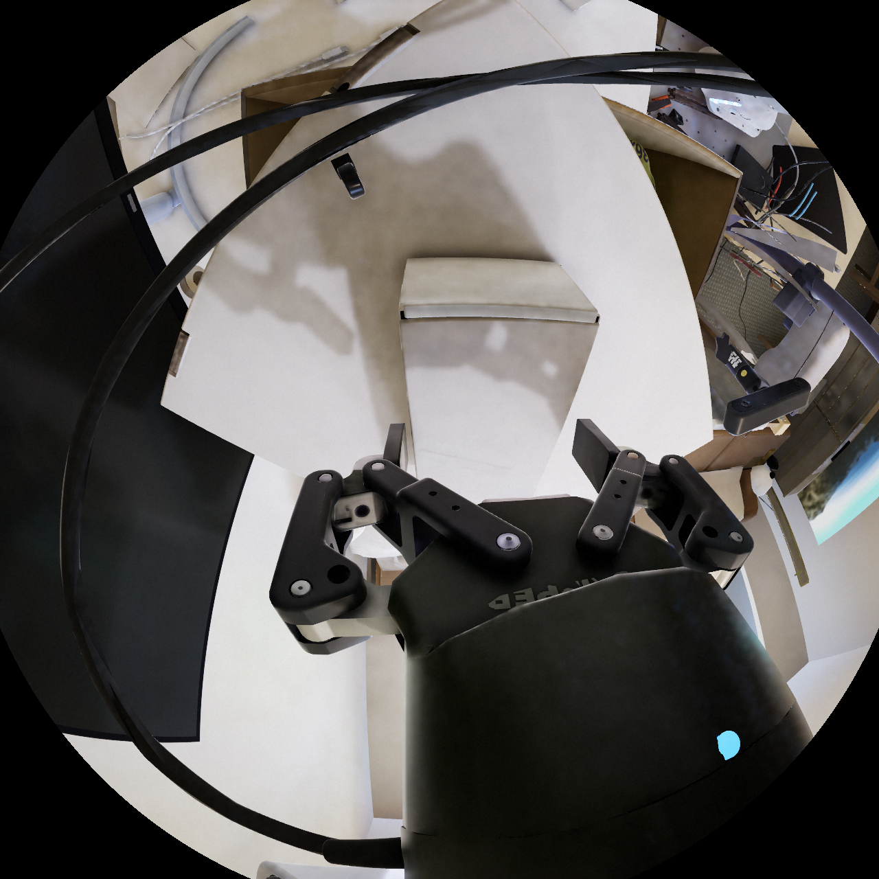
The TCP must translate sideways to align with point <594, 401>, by 0.09 meters to the right.
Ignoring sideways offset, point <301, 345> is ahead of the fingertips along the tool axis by 0.02 meters.
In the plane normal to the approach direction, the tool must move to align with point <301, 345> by 0.10 meters to the left and 0.04 meters up.
